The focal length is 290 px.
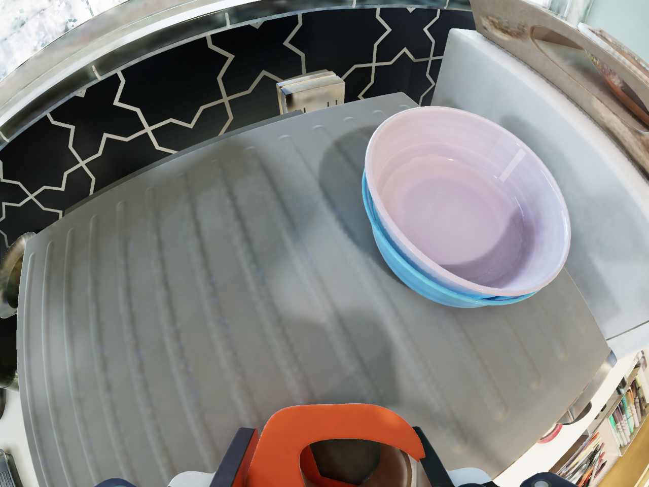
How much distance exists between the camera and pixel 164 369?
131 mm

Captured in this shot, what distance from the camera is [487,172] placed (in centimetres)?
16.7

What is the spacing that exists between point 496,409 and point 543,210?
0.114 meters

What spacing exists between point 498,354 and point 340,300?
0.313 feet

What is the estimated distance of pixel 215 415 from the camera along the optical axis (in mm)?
121

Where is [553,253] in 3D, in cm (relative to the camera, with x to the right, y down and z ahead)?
(11.4, 0.5, 11.3)

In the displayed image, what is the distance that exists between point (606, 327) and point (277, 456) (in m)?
0.312

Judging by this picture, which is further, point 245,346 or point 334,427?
point 245,346

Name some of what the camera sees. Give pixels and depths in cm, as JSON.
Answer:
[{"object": "blue bowl", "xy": [437, 294], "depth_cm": 12.2}]

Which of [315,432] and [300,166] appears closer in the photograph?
[315,432]

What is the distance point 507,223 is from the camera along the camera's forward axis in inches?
6.10

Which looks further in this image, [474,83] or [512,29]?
[474,83]

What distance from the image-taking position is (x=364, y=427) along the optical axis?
0.242 feet

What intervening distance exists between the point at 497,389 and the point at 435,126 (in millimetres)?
155

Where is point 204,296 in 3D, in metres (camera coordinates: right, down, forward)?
(-0.068, 0.030, 0.152)

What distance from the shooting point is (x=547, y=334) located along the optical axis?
0.135m

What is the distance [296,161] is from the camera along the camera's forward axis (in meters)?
0.203

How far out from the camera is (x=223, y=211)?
0.182 m
